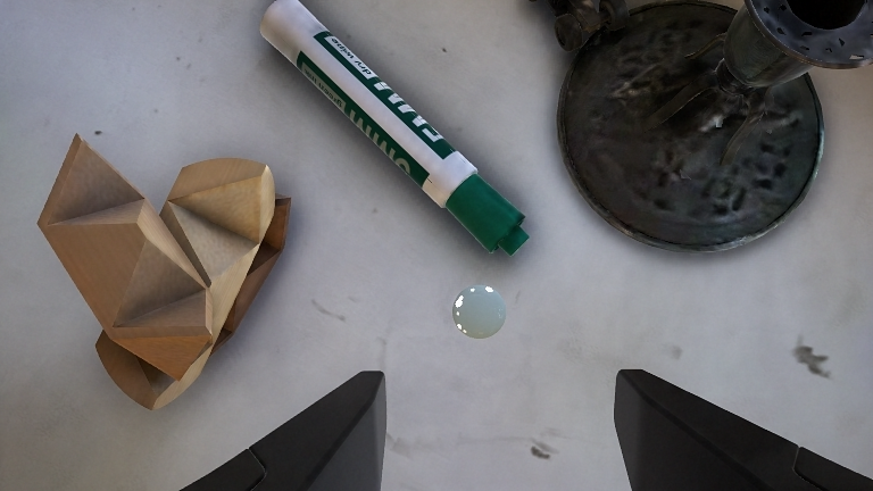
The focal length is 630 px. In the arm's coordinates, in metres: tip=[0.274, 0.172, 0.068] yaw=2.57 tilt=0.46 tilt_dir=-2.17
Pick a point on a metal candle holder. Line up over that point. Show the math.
Metal candle holder: at (639, 131)
Going straight down, the gripper lands at: (473, 381)
Offset right in the picture ≈ 0.056 m
Offset up in the picture ≈ 0.083 m
Picture right, in the arm's axes = (cos(yaw), sin(yaw)) = (cos(2.57), sin(2.57)) = (-0.841, 0.541)
Picture up, in the arm's axes = (-sin(yaw), cos(yaw)) = (-0.541, -0.841)
Move = offset right * picture right + offset up * picture up = 0.056 * (-0.841, 0.541) + 0.083 * (-0.541, -0.841) = (-0.092, -0.040) m
Target = tip + move = (0.274, 0.172) + (-0.092, -0.040) = (0.182, 0.132) m
Length of the move = sqrt((-0.092)^2 + (-0.040)^2) = 0.100 m
Lined up to begin with (within 0.02 m)? 0.100 >= 0.02, so no
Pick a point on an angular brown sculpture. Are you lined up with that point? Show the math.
Angular brown sculpture: at (143, 284)
Going straight down, the gripper lands at: (473, 381)
Offset right in the picture ≈ -0.085 m
Offset up in the picture ≈ 0.026 m
Picture right, in the arm's axes = (cos(yaw), sin(yaw)) = (cos(2.57), sin(2.57)) = (-0.841, 0.541)
Picture up, in the arm's axes = (-sin(yaw), cos(yaw)) = (-0.541, -0.841)
Move = offset right * picture right + offset up * picture up = -0.085 * (-0.841, 0.541) + 0.026 * (-0.541, -0.841) = (0.057, -0.068) m
Target = tip + move = (0.274, 0.172) + (0.057, -0.068) = (0.331, 0.104) m
Length of the move = sqrt(0.057^2 + (-0.068)^2) = 0.089 m
Lined up (within 0.02 m)? 0.089 >= 0.02, so no
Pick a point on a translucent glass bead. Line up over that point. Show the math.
Translucent glass bead: at (485, 310)
Going straight down, the gripper lands at: (473, 381)
Offset right in the picture ≈ 0.004 m
Offset up in the picture ≈ 0.023 m
Picture right, in the arm's axes = (cos(yaw), sin(yaw)) = (cos(2.57), sin(2.57)) = (-0.841, 0.541)
Picture up, in the arm's axes = (-sin(yaw), cos(yaw)) = (-0.541, -0.841)
Move = offset right * picture right + offset up * picture up = 0.004 * (-0.841, 0.541) + 0.023 * (-0.541, -0.841) = (-0.016, -0.017) m
Target = tip + move = (0.274, 0.172) + (-0.016, -0.017) = (0.258, 0.155) m
Length of the move = sqrt((-0.016)^2 + (-0.017)^2) = 0.023 m
Lined up to begin with (within 0.02 m)? 0.023 >= 0.02, so no
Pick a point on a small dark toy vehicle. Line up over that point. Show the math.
Small dark toy vehicle: at (608, 13)
Going straight down, the gripper lands at: (473, 381)
Offset right in the picture ≈ 0.050 m
Offset up in the picture ≈ 0.127 m
Picture right, in the arm's axes = (cos(yaw), sin(yaw)) = (cos(2.57), sin(2.57)) = (-0.841, 0.541)
Picture up, in the arm's axes = (-sin(yaw), cos(yaw)) = (-0.541, -0.841)
Move = offset right * picture right + offset up * picture up = 0.050 * (-0.841, 0.541) + 0.127 * (-0.541, -0.841) = (-0.111, -0.080) m
Target = tip + move = (0.274, 0.172) + (-0.111, -0.080) = (0.163, 0.092) m
Length of the move = sqrt((-0.111)^2 + (-0.080)^2) = 0.137 m
Lined up to begin with (within 0.02 m)? 0.137 >= 0.02, so no
